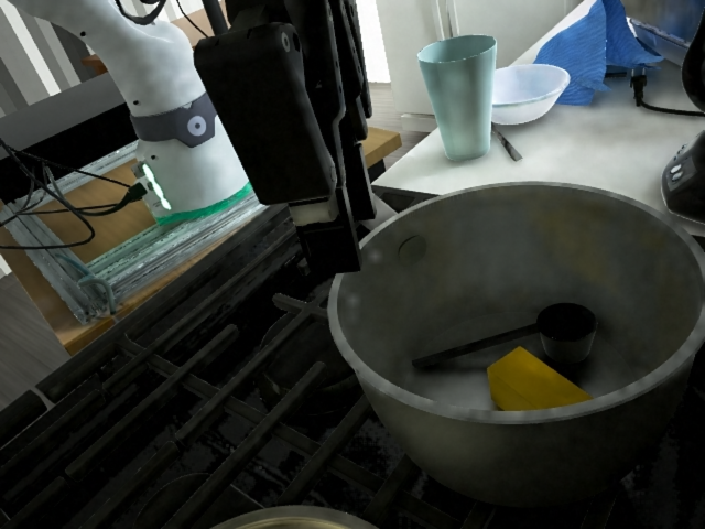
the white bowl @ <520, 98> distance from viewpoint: 782 millimeters
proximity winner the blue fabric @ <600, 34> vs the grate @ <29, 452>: the grate
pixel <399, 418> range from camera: 264 millimeters
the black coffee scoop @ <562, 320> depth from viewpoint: 365 millimeters
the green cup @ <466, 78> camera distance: 607 millimeters
